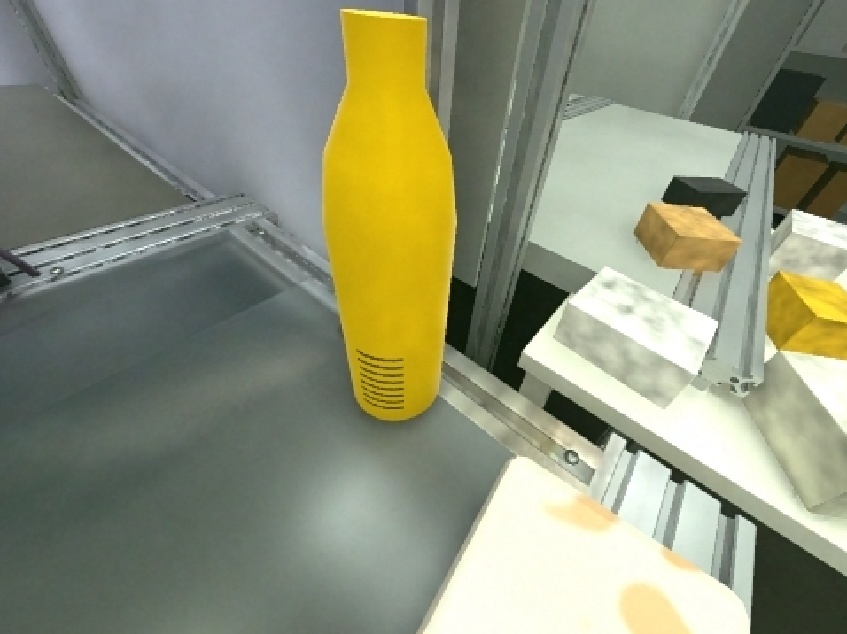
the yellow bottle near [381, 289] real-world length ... 20.3 cm
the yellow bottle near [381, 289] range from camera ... 15.0 cm
